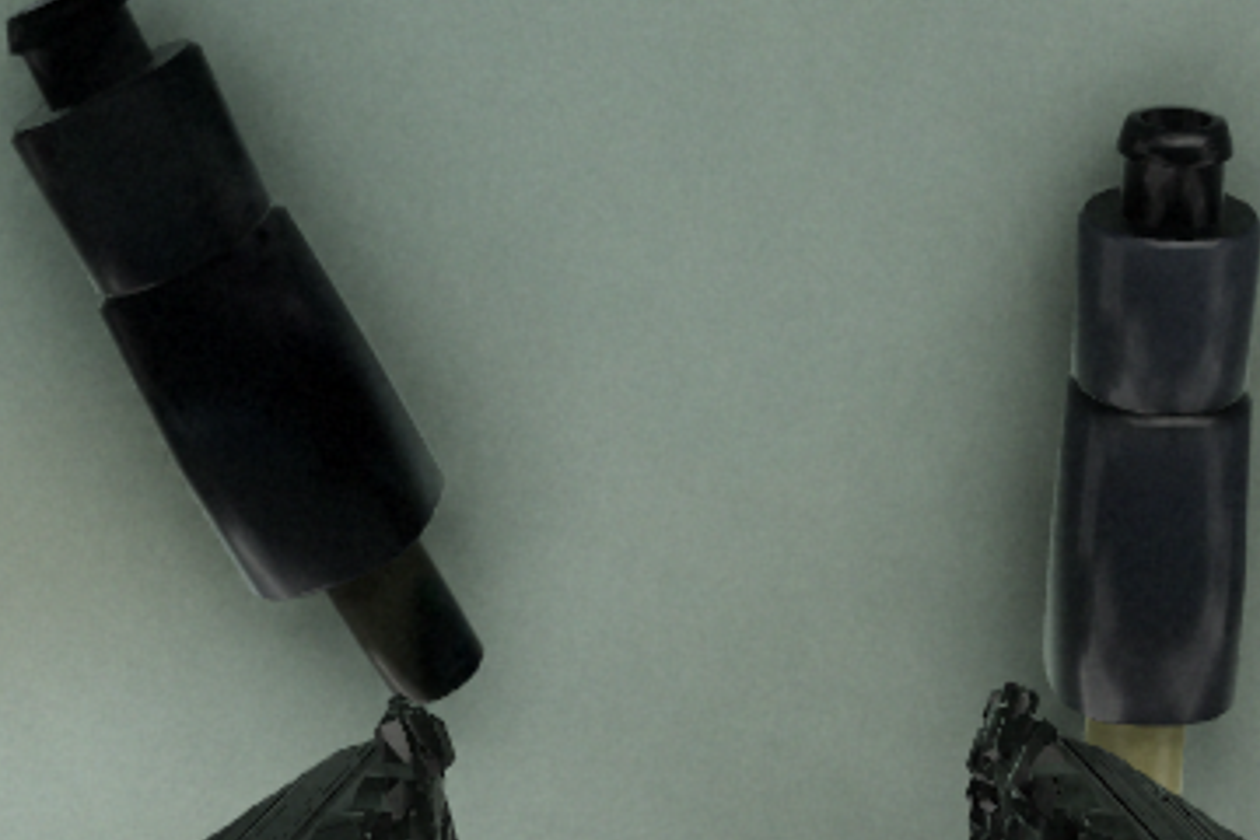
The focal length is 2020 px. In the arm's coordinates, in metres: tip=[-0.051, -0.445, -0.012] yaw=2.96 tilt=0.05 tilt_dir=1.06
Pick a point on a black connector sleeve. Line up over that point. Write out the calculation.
Black connector sleeve: pixel (1156, 428)
Spot straight below the gripper: (731, 318)
Offset right in the image ≈ 0.035 m
Offset up in the image ≈ -0.003 m
Image right, in the arm's axes = (cos(yaw), sin(yaw)) = (cos(2.96), sin(2.96)) = (-0.984, 0.181)
Image up, in the arm's axes = (-sin(yaw), cos(yaw)) = (-0.181, -0.984)
Move = offset right * image right + offset up * image up = 0.035 * (-0.984, 0.181) + (-0.003) * (-0.181, -0.984) = (-0.034, 0.009) m
Target = tip + move = (-0.051, -0.445) + (-0.034, 0.009) = (-0.085, -0.436) m
Length of the move = sqrt((-0.034)^2 + 0.009^2) = 0.035 m
Lined up before moving (within 0.02 m)? 0.035 >= 0.02, so no
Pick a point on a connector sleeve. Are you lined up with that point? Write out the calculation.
Connector sleeve: pixel (222, 362)
Spot straight below the gripper: (731, 318)
Offset right in the image ≈ -0.040 m
Offset up in the image ≈ 0.004 m
Image right, in the arm's axes = (cos(yaw), sin(yaw)) = (cos(2.96), sin(2.96)) = (-0.984, 0.181)
Image up, in the arm's axes = (-sin(yaw), cos(yaw)) = (-0.181, -0.984)
Move = offset right * image right + offset up * image up = -0.040 * (-0.984, 0.181) + 0.004 * (-0.181, -0.984) = (0.039, -0.011) m
Target = tip + move = (-0.051, -0.445) + (0.039, -0.011) = (-0.012, -0.456) m
Length of the move = sqrt(0.039^2 + (-0.011)^2) = 0.041 m
Lined up (within 0.02 m)? 0.041 >= 0.02, so no
